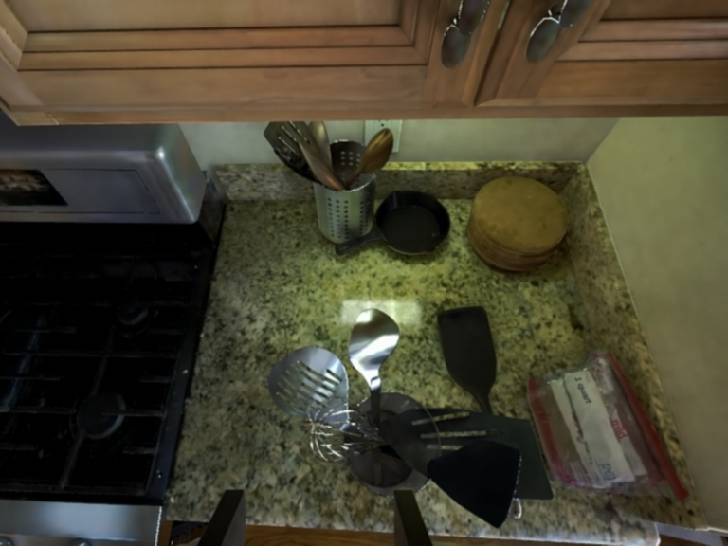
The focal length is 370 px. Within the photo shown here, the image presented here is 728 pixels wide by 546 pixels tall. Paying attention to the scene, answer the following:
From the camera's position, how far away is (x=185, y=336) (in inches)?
27.50

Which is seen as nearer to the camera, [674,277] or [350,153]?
[674,277]

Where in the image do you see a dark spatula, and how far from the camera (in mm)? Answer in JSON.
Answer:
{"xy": [484, 481], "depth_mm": 407}

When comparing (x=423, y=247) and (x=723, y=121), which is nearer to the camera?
(x=723, y=121)

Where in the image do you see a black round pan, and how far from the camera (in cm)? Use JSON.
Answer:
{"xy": [418, 227], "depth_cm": 82.9}

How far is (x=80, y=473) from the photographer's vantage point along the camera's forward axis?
2.001ft

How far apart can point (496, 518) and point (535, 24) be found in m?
0.415

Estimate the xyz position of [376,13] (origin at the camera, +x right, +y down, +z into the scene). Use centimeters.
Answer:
(0.6, -15.6, 22.6)

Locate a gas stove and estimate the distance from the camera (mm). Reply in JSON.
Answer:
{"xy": [100, 371], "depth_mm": 646}

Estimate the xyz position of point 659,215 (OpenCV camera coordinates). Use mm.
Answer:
(448, -88, 615)

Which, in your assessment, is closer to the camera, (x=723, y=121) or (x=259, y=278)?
(x=723, y=121)

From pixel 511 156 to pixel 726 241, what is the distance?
1.221 feet

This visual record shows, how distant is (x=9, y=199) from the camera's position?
61.8 centimetres

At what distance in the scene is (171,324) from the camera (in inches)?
29.05

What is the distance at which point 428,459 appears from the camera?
47.0cm

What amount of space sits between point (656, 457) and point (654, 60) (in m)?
0.545

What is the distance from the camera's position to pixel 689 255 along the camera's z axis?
0.560m

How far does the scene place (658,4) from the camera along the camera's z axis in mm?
232

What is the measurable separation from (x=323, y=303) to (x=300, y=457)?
10.94 inches

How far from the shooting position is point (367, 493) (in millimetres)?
602

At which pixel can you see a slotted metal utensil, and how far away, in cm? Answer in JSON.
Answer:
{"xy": [310, 358], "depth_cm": 45.3}

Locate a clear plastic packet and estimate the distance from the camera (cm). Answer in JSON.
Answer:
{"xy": [605, 442], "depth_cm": 58.1}

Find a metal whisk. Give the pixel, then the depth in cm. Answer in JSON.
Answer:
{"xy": [315, 422], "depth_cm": 40.9}
